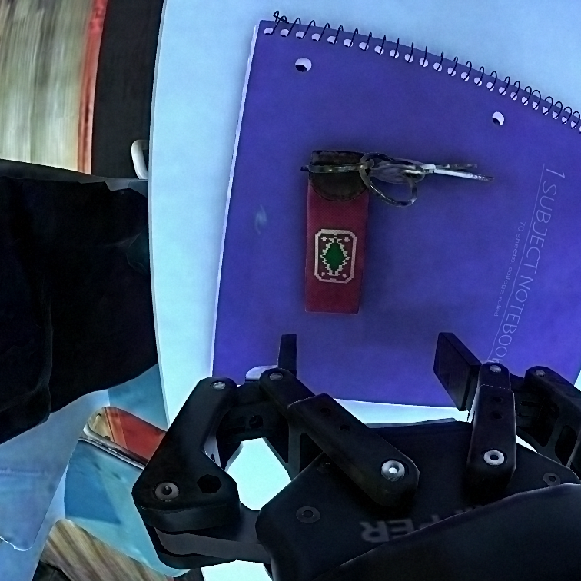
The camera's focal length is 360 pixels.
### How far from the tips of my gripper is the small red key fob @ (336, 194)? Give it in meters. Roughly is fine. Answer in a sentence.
From the fingertips, the distance to the small red key fob comes to 0.07 m.

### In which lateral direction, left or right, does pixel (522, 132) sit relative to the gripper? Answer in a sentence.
Horizontally, pixel (522, 132) is offset from the gripper to the right.

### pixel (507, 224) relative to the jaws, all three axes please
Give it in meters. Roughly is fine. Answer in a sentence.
To land the fingertips on pixel (507, 224), translate the gripper 0.09 m to the right, 0.06 m up and 0.03 m forward.

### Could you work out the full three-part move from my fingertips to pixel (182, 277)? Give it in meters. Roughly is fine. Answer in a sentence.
For the jaws to reach pixel (182, 277), they need to travel 0.10 m to the left, 0.03 m up and 0.04 m forward.

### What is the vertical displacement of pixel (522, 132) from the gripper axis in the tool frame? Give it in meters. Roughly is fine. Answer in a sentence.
In the gripper's frame, pixel (522, 132) sits relative to its pointing line, up or down, at 0.12 m up.

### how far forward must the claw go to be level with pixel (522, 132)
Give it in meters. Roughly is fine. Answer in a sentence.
Along the tool axis, pixel (522, 132) sits beyond the tool tip by 0.02 m.

